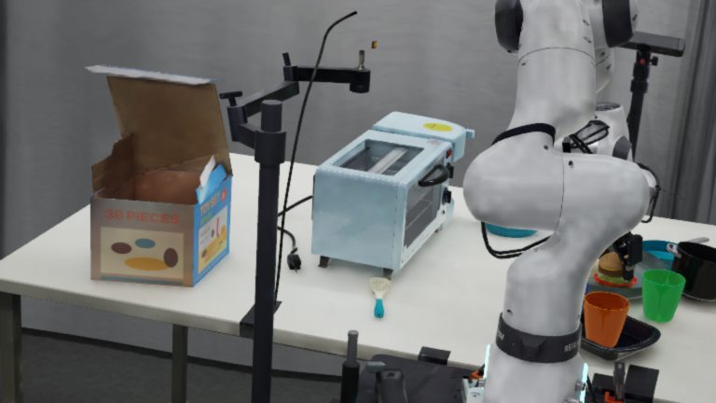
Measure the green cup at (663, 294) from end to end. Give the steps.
Real size: about 10.1 cm
Endpoints: (663, 269), (663, 321)
Size in the image = 321 - 269 = 52 px
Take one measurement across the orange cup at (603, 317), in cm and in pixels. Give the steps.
Real size: about 6.9 cm
Endpoints: (584, 313), (624, 323)
Size in the image = sqrt((624 - 584)^2 + (323 - 313)^2) = 41 px
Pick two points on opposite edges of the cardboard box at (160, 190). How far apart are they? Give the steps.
Real size: about 40.5 cm
Endpoints: (157, 71), (163, 285)
Size in the image = sqrt((163 - 157)^2 + (285 - 71)^2) = 214 px
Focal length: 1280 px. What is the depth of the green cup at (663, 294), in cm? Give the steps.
Depth = focal length * real size / size in the image = 1280 * 10.1 / 52 = 248.6 cm
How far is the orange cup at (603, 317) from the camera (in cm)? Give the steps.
Depth = focal length * real size / size in the image = 1280 * 6.9 / 41 = 215.4 cm
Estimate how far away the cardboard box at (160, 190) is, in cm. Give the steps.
Depth = focal length * real size / size in the image = 1280 * 40.5 / 214 = 242.2 cm
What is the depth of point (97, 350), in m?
3.82
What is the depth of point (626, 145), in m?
2.24
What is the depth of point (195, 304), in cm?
228.3
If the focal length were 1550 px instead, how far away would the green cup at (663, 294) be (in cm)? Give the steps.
Depth = focal length * real size / size in the image = 1550 * 10.1 / 52 = 301.1 cm
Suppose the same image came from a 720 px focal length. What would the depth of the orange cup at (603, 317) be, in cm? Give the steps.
Depth = focal length * real size / size in the image = 720 * 6.9 / 41 = 121.2 cm
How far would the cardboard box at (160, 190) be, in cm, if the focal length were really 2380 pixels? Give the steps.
Depth = focal length * real size / size in the image = 2380 * 40.5 / 214 = 450.4 cm
